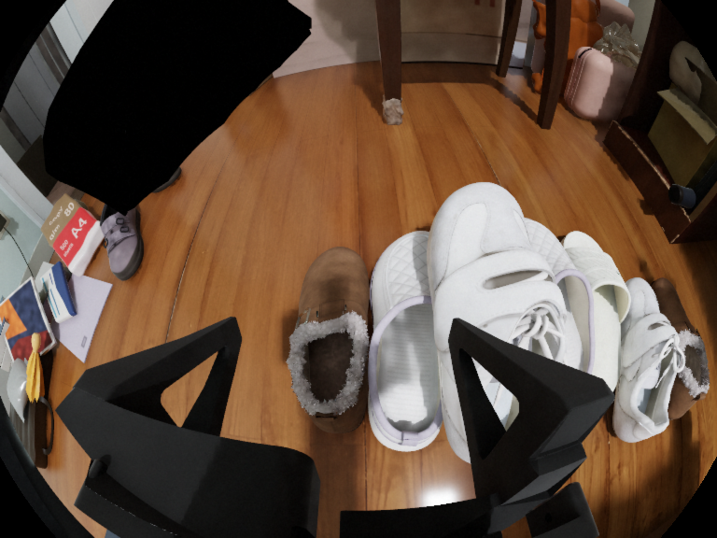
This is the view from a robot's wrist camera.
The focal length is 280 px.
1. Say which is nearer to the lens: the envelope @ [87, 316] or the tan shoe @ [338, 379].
the tan shoe
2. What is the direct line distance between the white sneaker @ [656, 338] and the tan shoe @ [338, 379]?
41.3 centimeters
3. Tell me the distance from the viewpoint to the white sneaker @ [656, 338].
19.5 centimeters
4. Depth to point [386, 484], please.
25.6 centimeters
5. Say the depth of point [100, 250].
54.0 centimeters
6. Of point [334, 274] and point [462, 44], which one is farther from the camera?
point [462, 44]
